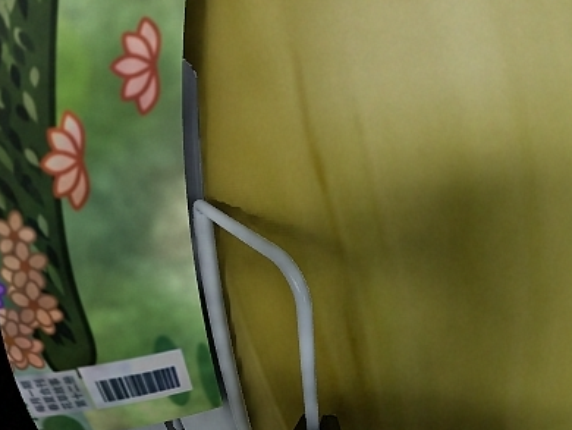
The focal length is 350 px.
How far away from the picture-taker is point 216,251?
0.106 m

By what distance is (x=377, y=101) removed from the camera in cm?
7.3

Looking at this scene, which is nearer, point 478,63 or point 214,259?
point 478,63

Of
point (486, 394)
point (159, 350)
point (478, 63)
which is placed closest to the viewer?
point (478, 63)

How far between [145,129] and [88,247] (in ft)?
0.116

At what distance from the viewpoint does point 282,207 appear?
93mm

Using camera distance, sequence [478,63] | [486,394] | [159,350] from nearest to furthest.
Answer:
[478,63] → [486,394] → [159,350]

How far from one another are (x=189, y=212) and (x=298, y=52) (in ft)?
0.183

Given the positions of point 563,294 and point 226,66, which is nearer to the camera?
point 563,294

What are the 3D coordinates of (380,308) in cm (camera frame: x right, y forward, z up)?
(2.4, 8.8, -2.5)

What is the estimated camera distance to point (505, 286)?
7.1cm

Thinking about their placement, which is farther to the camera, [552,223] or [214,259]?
[214,259]

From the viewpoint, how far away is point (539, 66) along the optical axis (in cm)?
5.4

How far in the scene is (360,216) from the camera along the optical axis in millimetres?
83

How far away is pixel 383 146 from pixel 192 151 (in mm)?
54

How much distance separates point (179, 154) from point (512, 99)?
0.270 feet

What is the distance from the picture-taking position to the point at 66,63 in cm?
7.1

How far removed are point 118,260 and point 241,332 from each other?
0.156ft

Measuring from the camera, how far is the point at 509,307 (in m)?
0.072

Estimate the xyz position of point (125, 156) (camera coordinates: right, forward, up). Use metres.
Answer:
(-0.042, 0.085, 0.014)

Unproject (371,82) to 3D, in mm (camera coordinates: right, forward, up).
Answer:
(19, 73, 29)

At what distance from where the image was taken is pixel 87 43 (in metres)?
0.071

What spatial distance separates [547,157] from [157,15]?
100 mm
